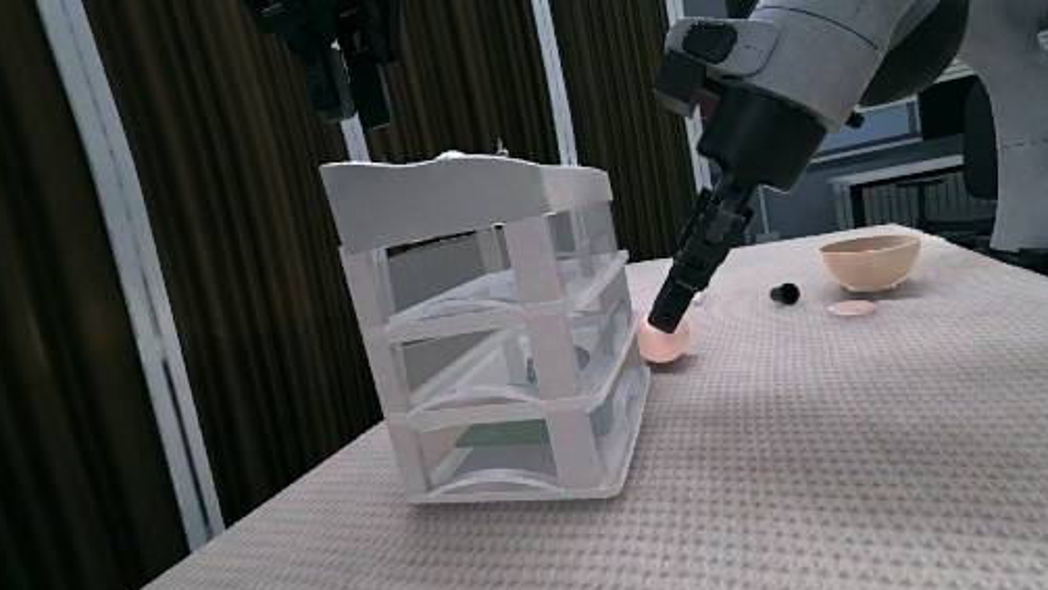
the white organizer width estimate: 21.5 centimeters
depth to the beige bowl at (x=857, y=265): 59.5 centimeters
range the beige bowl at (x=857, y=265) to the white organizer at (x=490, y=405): 50.3 centimeters
